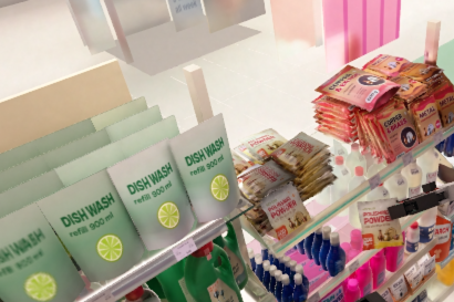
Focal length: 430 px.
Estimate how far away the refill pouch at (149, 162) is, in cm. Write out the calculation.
True size ≈ 29.7 cm
Edge pixels: (125, 118), (187, 233)
Apparent size = sqrt((187 - 125)^2 + (233 - 118)^2) = 131 px
Distance = focal length * true size / apparent size = 430 * 29.7 / 131 = 97.5 cm
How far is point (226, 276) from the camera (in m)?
1.124
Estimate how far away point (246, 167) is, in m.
1.335
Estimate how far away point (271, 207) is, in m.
1.200
